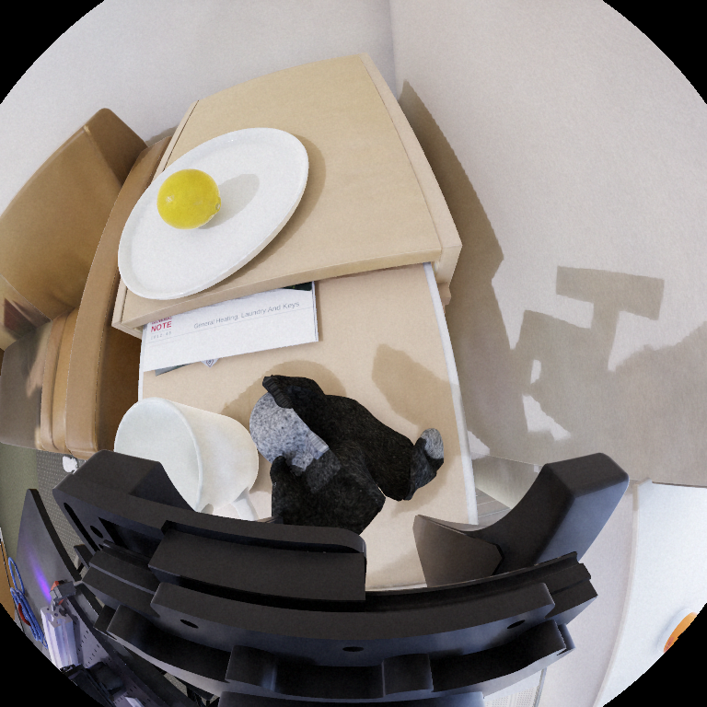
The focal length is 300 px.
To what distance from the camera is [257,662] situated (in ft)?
0.07

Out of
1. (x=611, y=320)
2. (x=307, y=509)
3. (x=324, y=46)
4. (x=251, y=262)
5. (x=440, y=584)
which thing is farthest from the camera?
(x=324, y=46)

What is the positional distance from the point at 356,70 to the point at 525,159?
0.37 metres

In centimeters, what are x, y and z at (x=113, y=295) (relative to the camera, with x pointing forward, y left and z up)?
(35.1, 37.1, 8.9)

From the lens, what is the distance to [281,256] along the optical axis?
10.21 inches

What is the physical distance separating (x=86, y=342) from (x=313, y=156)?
42.1 centimetres

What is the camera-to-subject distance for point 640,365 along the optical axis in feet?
0.47

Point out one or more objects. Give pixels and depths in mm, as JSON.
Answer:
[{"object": "yellow lemon", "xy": [181, 191], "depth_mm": 221}, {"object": "sock", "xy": [312, 485], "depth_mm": 143}]

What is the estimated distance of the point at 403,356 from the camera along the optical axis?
25.6 cm

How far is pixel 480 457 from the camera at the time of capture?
598 millimetres

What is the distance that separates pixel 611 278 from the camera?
0.527ft

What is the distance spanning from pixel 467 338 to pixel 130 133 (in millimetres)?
942

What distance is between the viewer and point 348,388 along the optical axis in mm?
255

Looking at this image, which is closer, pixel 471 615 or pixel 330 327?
pixel 471 615

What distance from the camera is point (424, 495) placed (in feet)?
0.73

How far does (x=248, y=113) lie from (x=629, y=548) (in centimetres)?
72.2

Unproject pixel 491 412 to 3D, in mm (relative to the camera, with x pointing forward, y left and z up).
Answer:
(503, -254, -110)

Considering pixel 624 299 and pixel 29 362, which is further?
pixel 29 362
